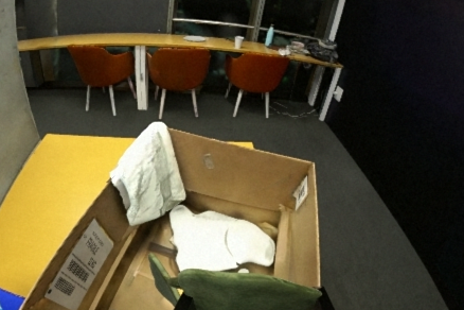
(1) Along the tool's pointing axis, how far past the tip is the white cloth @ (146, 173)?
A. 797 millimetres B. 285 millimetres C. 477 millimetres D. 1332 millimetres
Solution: B. 285 millimetres
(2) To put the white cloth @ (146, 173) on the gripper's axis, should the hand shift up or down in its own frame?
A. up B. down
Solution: A. up
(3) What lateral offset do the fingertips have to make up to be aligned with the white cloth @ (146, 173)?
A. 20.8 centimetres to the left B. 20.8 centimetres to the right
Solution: A. 20.8 centimetres to the left
